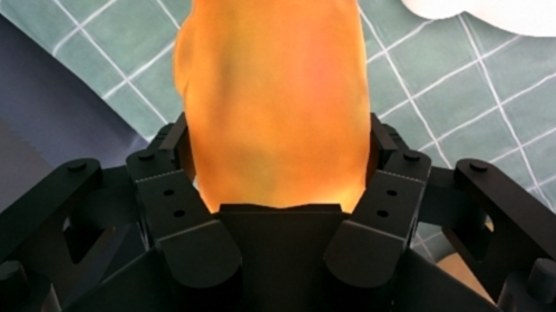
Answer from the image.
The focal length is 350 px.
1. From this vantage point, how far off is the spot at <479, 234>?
The spot at <479, 234> lies at roughly 109 millimetres from the camera.
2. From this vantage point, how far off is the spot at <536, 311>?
The spot at <536, 311> lies at roughly 72 millimetres from the camera.
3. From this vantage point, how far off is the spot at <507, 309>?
The spot at <507, 309> lies at roughly 77 millimetres from the camera.
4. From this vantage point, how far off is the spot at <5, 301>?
The spot at <5, 301> lies at roughly 72 millimetres from the camera.
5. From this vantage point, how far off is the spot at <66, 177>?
The spot at <66, 177> lies at roughly 100 millimetres from the camera.
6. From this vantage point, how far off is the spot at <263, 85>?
The spot at <263, 85> lies at roughly 104 millimetres from the camera.
